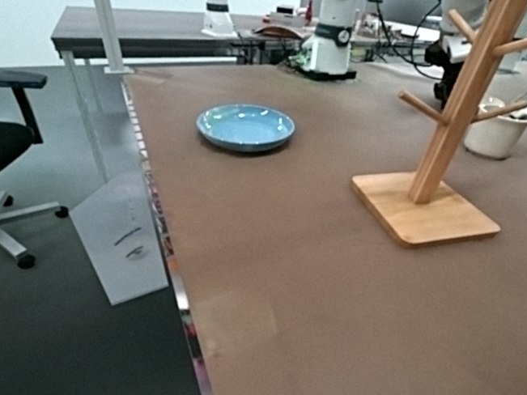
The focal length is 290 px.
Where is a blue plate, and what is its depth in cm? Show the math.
Pixel: (233, 135)
Opposite edges: (198, 128), (293, 128)
Span in pixels = 293 - 198 = 95 px
Physical span ≈ 19.3 cm
Distance from the camera = focal length × physical span / span in pixels = 290 × 19.3 / 95 = 58.9 cm
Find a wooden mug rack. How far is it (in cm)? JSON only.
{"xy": [422, 218], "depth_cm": 41.3}
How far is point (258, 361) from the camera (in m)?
0.253
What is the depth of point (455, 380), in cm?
25.4
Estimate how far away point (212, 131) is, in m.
0.604
